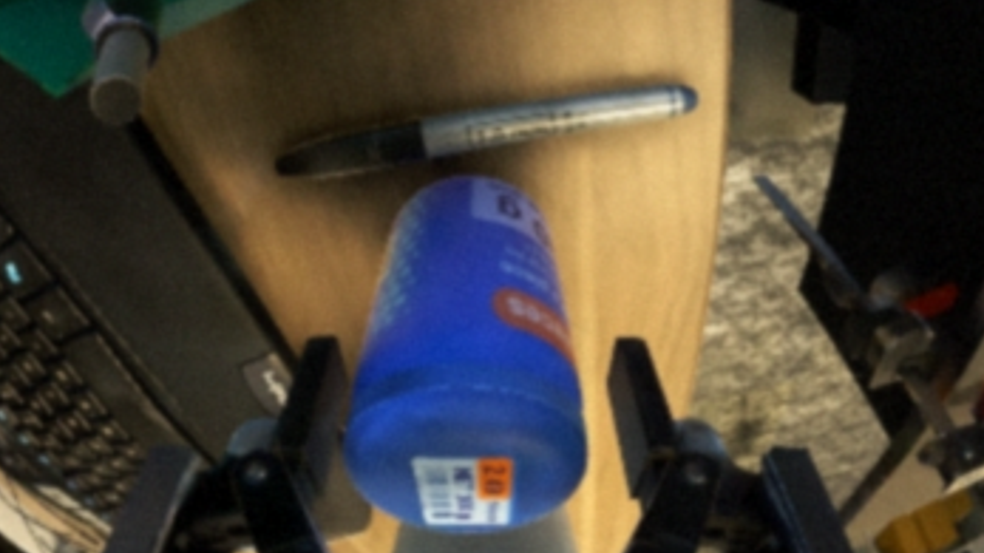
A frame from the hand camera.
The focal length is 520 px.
1. How does the arm need to move the fingertips, in the gripper frame, to reach the spot at (500, 24)? Tell me briefly.
Move the gripper 0.7 cm to the right, 7.4 cm up and 5.3 cm forward.
